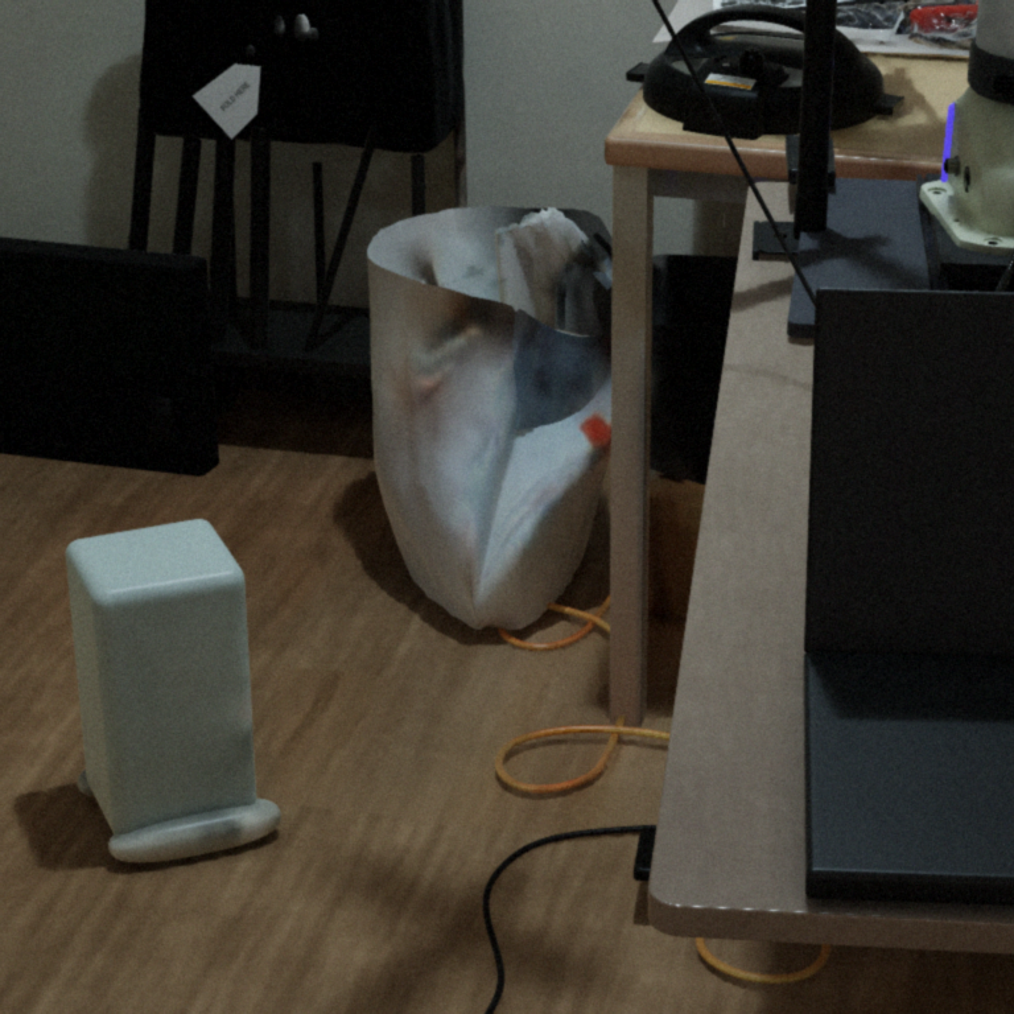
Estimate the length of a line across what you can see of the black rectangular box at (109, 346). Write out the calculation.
True span: about 32.2 cm
Opposite edges: (109, 248), (109, 466)
Apparent span = 466 - 248 = 218 px
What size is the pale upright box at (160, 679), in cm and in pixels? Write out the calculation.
True span: about 35.5 cm
Opposite edges: (137, 529), (188, 856)
Apparent span = sqrt((188 - 137)^2 + (856 - 529)^2) = 331 px
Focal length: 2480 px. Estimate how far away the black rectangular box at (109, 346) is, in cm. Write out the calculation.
Distance from the camera = focal length * true span / apparent span = 2480 * 32.2 / 218 = 366.3 cm
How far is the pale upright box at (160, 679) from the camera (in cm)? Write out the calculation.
Distance from the camera = focal length * true span / apparent span = 2480 * 35.5 / 331 = 266.0 cm
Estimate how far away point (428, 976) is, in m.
2.502
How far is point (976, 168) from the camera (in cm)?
209.1
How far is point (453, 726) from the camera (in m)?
2.941
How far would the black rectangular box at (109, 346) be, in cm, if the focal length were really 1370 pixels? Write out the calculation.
Distance from the camera = focal length * true span / apparent span = 1370 * 32.2 / 218 = 202.4 cm
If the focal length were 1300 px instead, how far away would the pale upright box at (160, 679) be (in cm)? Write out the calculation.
Distance from the camera = focal length * true span / apparent span = 1300 * 35.5 / 331 = 139.4 cm
